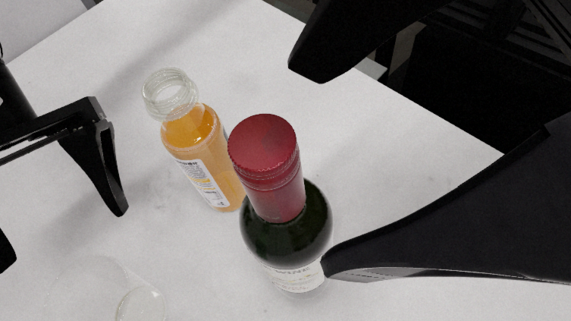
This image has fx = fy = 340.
Operator: depth of the wine bottle seen at (283, 220)
(in cm) No need to be exact. Tell me briefly.
Robot: Around 18 centimetres.
Operator: Looking at this photo, what's the depth of the orange juice bottle seen at (216, 176)? (in cm) No need to be exact. Tell me briefly.
Robot: Looks like 31 centimetres.
Operator: As seen in the photo, which lies farther from the camera: the transparent cup seen at (86, 304) or point (492, 171)? Answer in a sentence.
Robot: The transparent cup seen at (86, 304) is deeper.
Operator: Camera-to-point (192, 58) range? (in cm) No need to be exact. Answer in a sentence.
Robot: Point (192, 58) sits about 52 centimetres away.
Operator: For this image, determine the depth of point (28, 51). (in cm) No need to be exact. Tell me briefly.
Robot: 57 centimetres from the camera.
Operator: From where this photo was taken, how far away is point (232, 149)? (in cm) No need to be exact. Tell me briefly.
Robot: Approximately 14 centimetres.
